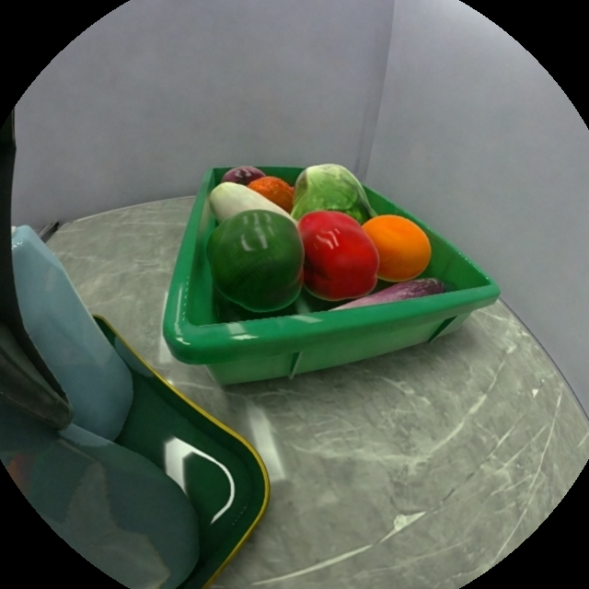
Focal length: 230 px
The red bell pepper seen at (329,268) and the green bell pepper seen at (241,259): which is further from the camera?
red bell pepper

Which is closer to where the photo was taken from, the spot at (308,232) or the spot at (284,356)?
spot at (284,356)

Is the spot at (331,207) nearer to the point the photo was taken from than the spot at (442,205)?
Yep.

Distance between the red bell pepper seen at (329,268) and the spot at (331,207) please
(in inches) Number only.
4.6

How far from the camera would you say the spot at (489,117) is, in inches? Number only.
7.2

